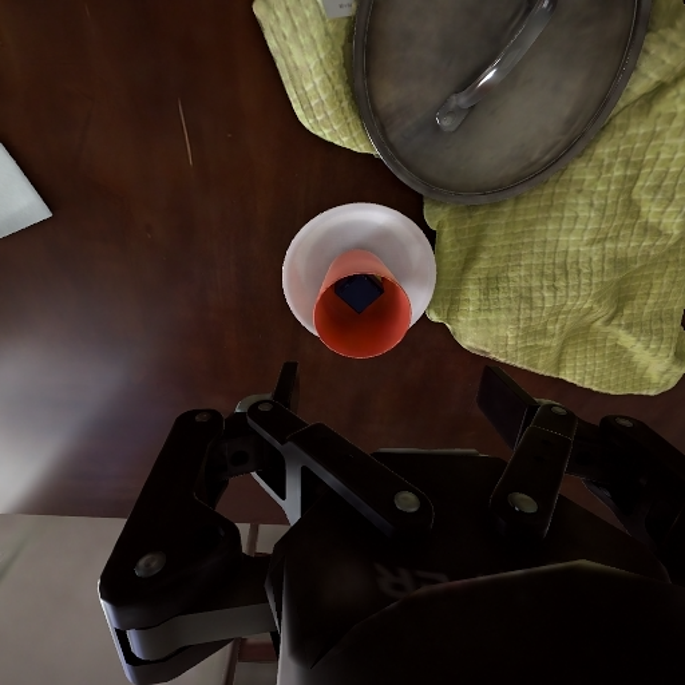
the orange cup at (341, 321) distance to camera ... 31.9 cm
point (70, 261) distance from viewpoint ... 32.9 cm
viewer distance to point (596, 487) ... 11.8 cm
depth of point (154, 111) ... 26.6 cm
